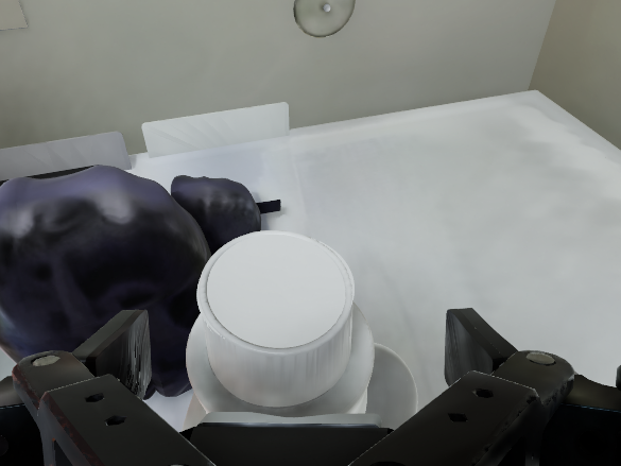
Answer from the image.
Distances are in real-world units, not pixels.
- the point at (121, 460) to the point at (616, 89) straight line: 103.8 centimetres
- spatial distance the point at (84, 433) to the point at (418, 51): 99.4 centimetres
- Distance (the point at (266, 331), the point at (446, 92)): 100.5 centimetres
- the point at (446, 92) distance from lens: 104.6 centimetres
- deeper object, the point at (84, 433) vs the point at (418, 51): The point at (418, 51)
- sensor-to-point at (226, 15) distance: 82.0 centimetres
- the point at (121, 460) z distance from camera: 6.4 centimetres
